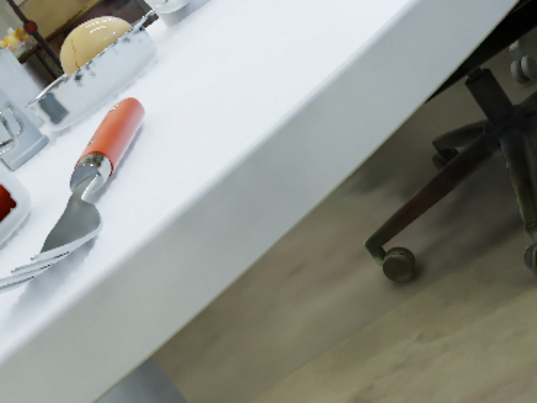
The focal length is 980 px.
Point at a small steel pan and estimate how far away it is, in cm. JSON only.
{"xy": [128, 53], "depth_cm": 62.1}
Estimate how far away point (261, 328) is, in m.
2.20
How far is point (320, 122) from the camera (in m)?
0.26
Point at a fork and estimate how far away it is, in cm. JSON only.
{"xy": [122, 131], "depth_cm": 37.5}
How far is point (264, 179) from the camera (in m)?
0.26
